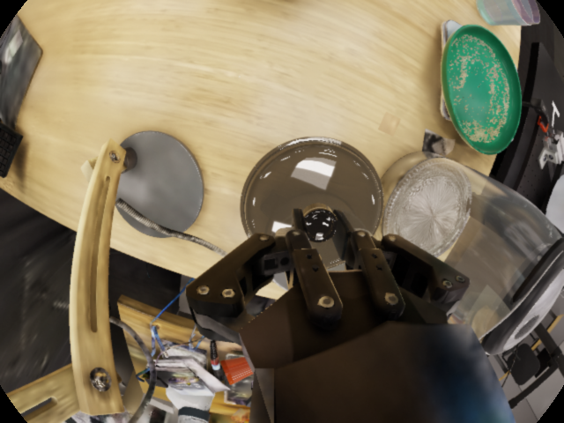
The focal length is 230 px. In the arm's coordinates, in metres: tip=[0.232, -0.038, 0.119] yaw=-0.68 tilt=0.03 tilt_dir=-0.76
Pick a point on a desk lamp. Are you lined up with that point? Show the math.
Desk lamp: at (161, 184)
Going straight down, the gripper lands at: (300, 180)
Offset right in the picture: about -0.174 m
Offset up in the picture: about -0.001 m
Picture right, in the arm's axes = (cos(yaw), sin(yaw)) = (cos(-0.68), sin(-0.68)) = (0.778, -0.629)
Picture up, in the arm's axes = (-sin(yaw), cos(yaw)) = (0.629, 0.778)
Move = offset right * picture right + offset up * picture up = -0.174 * (0.778, -0.629) + (-0.001) * (0.629, 0.778) = (-0.136, 0.109) m
Target = tip + move = (0.232, -0.038) + (-0.136, 0.109) = (0.096, 0.071) m
Distance to move = sqrt((-0.136)^2 + 0.109^2) = 0.174 m
Lined up (within 0.02 m)? 0.174 >= 0.02, so no
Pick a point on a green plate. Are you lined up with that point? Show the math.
Green plate: at (502, 138)
Going straight down, the gripper lands at: (300, 180)
Offset right in the picture: about 0.311 m
Offset up in the picture: about 0.099 m
Picture right, in the arm's axes = (cos(yaw), sin(yaw)) = (cos(-0.68), sin(-0.68)) = (0.778, -0.629)
Picture up, in the arm's axes = (-sin(yaw), cos(yaw)) = (0.629, 0.778)
Move = offset right * picture right + offset up * picture up = 0.311 * (0.778, -0.629) + 0.099 * (0.629, 0.778) = (0.304, -0.119) m
Target = tip + move = (0.232, -0.038) + (0.304, -0.119) = (0.536, -0.157) m
Distance to move = sqrt(0.304^2 + (-0.119)^2) = 0.326 m
Lined up (within 0.02 m)? 0.326 >= 0.02, so no
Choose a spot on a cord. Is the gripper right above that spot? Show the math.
Cord: at (174, 233)
Going straight down, the gripper lands at: (300, 180)
Offset right in the picture: about -0.140 m
Offset up in the picture: about -0.040 m
Picture right, in the arm's axes = (cos(yaw), sin(yaw)) = (cos(-0.68), sin(-0.68)) = (0.778, -0.629)
Picture up, in the arm's axes = (-sin(yaw), cos(yaw)) = (0.629, 0.778)
Move = offset right * picture right + offset up * picture up = -0.140 * (0.778, -0.629) + (-0.040) * (0.629, 0.778) = (-0.134, 0.057) m
Target = tip + move = (0.232, -0.038) + (-0.134, 0.057) = (0.098, 0.019) m
Distance to move = sqrt((-0.134)^2 + 0.057^2) = 0.146 m
Lined up (within 0.02 m)? 0.146 >= 0.02, so no
